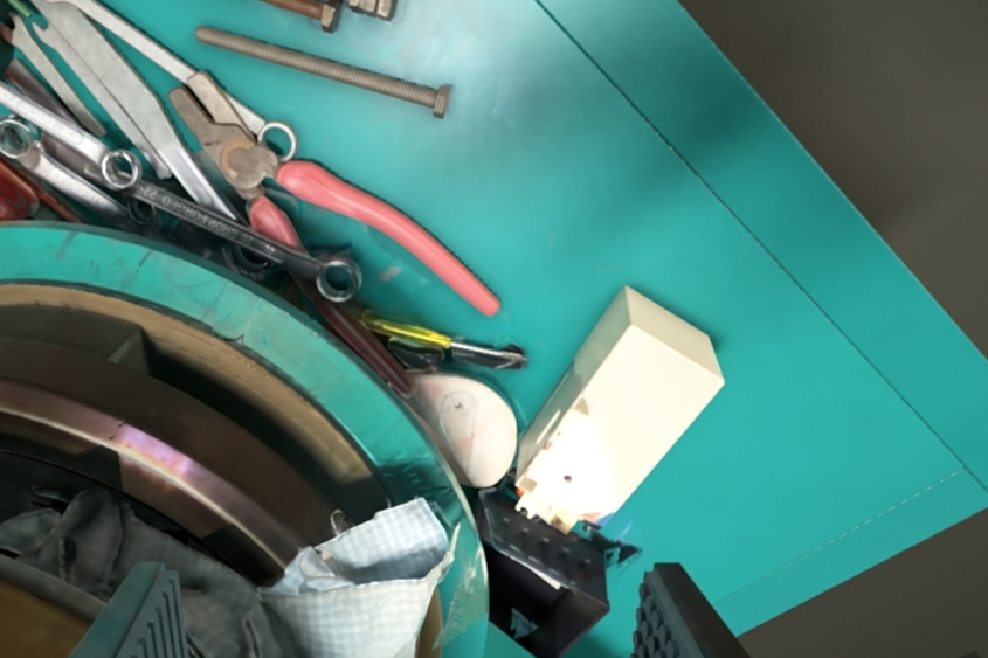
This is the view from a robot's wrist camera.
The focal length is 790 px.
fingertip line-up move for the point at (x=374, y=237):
left by 1.9cm / up by 1.1cm
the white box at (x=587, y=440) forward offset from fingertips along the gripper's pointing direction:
30.9cm
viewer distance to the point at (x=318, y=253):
51.6cm
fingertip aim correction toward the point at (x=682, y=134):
right by 15.6cm / up by 7.4cm
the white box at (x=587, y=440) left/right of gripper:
right
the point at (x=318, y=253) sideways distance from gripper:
left by 5.6cm
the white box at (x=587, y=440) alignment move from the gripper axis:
right by 11.3cm / down by 10.2cm
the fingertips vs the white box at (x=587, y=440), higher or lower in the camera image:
lower
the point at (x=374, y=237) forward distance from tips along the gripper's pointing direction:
37.5cm
